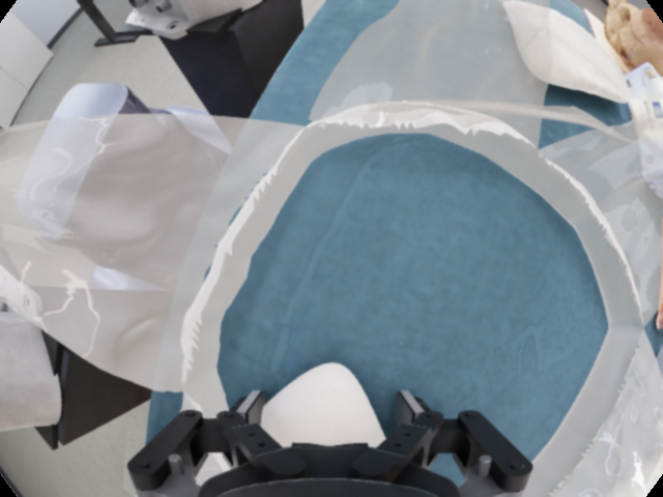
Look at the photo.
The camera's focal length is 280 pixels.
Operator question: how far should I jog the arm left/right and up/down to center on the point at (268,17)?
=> Left: 7.4 cm, up: 38.2 cm
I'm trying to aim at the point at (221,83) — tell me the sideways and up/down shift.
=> Left: 15.5 cm, up: 35.3 cm
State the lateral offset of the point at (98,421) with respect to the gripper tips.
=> Left: 30.2 cm
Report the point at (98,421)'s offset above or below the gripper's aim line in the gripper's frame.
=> Down: 11.7 cm
